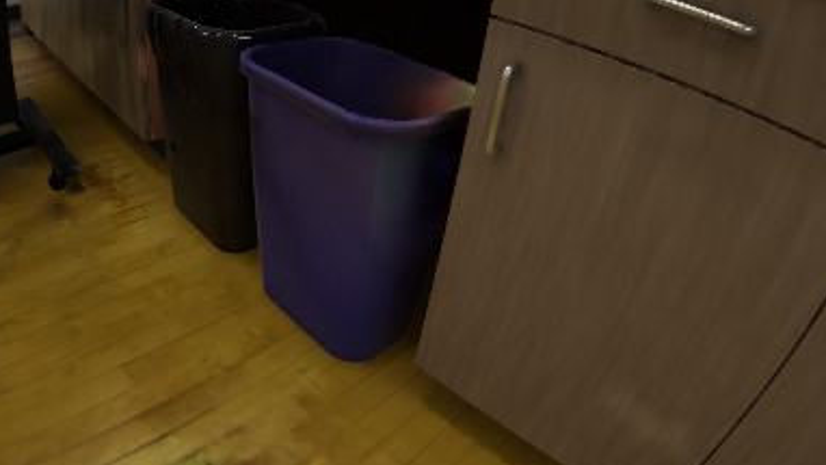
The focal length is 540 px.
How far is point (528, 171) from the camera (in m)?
0.59
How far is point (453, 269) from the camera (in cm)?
71.4
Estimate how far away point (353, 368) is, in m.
0.92
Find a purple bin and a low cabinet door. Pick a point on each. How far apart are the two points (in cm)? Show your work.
Purple bin: pixel (334, 135), depth ≈ 71.7 cm
Low cabinet door: pixel (584, 210), depth ≈ 55.7 cm
Difference in the image plane ≈ 30.2 cm
Depth difference = 71.7 - 55.7 = 16.0 cm
Distance = √(difference in the image plane² + depth difference²) = √(30.2² + 16.0²) = 34.2 cm
